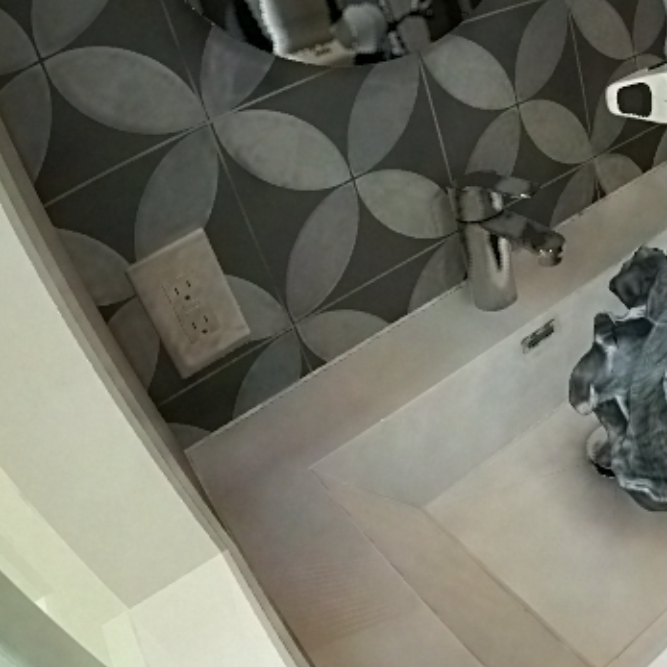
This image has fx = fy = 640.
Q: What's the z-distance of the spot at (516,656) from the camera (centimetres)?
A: 39.6
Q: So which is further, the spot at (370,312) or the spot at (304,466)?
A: spot at (370,312)
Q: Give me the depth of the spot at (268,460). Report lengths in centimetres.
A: 59.2
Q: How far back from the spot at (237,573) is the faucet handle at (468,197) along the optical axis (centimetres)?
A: 25.7
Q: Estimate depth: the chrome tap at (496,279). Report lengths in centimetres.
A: 64.3
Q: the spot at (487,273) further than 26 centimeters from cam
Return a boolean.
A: true
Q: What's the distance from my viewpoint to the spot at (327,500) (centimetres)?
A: 52.5
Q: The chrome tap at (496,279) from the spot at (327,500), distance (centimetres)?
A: 28.8
